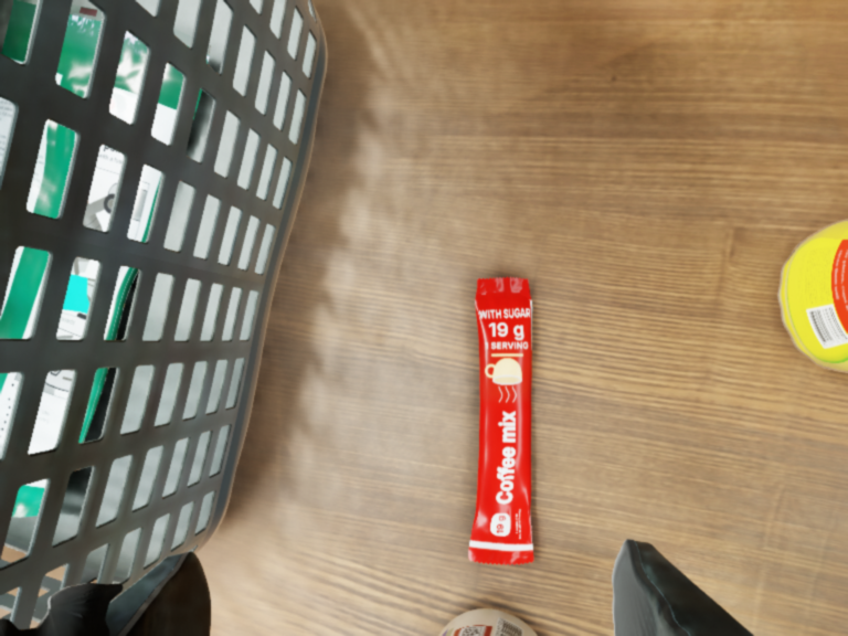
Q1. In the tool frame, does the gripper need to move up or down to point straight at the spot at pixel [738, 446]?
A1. down

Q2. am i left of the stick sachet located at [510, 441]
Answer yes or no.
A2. Yes

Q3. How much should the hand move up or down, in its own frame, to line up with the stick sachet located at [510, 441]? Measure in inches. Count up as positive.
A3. -4.8

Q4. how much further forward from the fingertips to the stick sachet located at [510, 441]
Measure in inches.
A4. 8.6

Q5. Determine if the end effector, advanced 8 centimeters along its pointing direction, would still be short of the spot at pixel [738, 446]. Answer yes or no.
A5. Yes

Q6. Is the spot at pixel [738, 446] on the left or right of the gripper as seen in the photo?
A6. right

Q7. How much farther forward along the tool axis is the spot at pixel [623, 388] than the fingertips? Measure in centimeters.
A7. 22.7

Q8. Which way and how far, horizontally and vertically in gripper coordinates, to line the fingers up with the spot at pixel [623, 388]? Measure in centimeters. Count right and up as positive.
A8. +11.3, -9.4

